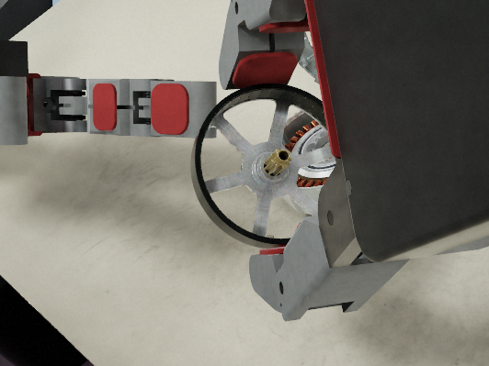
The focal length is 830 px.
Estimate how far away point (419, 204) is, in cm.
23.2
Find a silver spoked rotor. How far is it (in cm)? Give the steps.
Pixel: (258, 164)
Edge pixels: (238, 240), (282, 84)
Size in the image = √((282 - 238)² + (240 - 84)²) = 162 px
Real size ≈ 8.6 cm
Depth = focal length · real size / size in the image = 830 · 8.6 / 162 = 44.1 cm
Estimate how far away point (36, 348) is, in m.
1.678
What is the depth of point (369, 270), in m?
0.325
